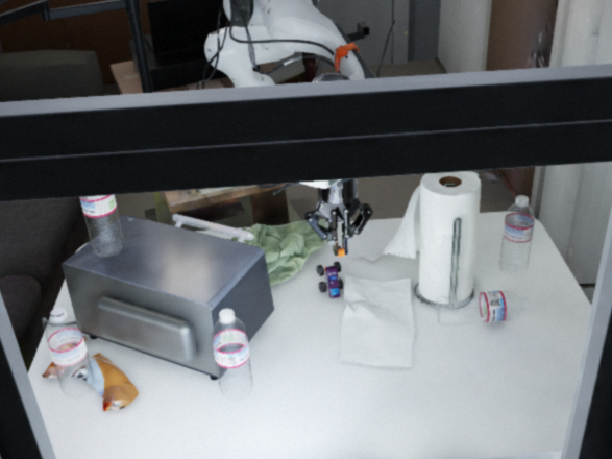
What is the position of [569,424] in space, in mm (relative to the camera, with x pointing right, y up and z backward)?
(402, -296, -1105)

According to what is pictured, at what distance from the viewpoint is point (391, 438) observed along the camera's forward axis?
51.05 inches

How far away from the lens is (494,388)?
4.548 ft

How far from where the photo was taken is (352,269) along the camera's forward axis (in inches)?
67.88

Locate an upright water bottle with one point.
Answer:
(518, 240)

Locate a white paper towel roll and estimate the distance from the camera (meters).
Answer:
(430, 235), 1.511 meters

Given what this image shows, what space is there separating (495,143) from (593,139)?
0.097 metres

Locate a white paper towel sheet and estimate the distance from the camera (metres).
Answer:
(376, 315), 1.562 metres

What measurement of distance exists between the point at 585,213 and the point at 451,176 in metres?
1.399

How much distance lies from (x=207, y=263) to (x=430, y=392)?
0.497 metres

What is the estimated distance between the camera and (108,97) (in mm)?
680

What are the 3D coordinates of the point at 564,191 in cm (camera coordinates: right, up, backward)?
(102.8, 15.2, -286.0)

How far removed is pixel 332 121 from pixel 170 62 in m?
2.131

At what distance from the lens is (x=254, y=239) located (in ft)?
5.732

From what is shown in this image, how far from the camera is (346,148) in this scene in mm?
692

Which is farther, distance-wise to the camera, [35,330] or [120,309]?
[35,330]

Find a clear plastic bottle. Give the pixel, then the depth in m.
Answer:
(494, 309), 1.506 m

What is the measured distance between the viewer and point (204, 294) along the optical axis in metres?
1.341

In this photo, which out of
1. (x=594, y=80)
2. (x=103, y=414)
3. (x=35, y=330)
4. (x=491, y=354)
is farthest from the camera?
(x=35, y=330)

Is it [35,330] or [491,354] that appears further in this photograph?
[35,330]

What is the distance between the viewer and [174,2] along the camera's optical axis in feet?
8.468

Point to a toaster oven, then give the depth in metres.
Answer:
[138, 286], 1.378 metres
